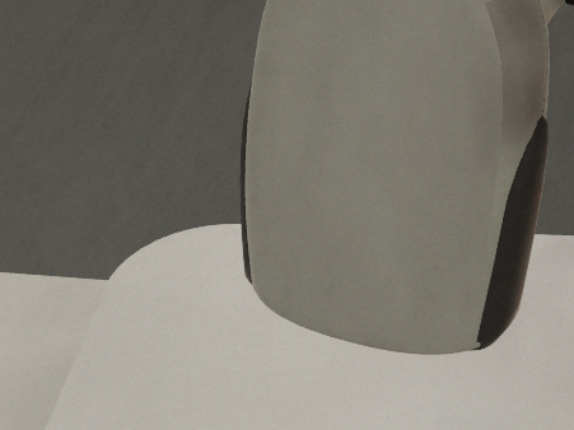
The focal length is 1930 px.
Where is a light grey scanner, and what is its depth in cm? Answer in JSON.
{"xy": [371, 1], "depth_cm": 39.9}
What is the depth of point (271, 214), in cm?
42.0
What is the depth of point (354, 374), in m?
0.63
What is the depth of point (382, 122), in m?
0.40
